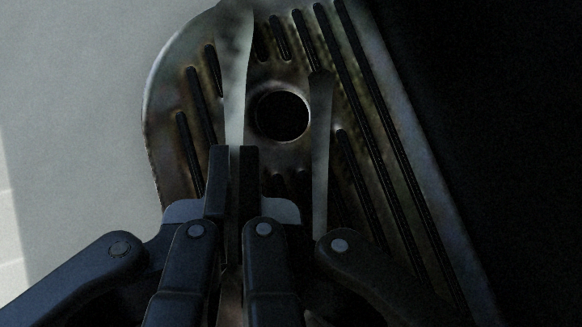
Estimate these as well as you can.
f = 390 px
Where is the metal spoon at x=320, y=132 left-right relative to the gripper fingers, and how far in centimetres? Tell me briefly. Probably 3.6 centimetres right.
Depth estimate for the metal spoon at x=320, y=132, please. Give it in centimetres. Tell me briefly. That's 16.4 centimetres.
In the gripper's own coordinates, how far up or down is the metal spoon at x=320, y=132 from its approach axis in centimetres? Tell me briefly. Just 0.2 centimetres up.
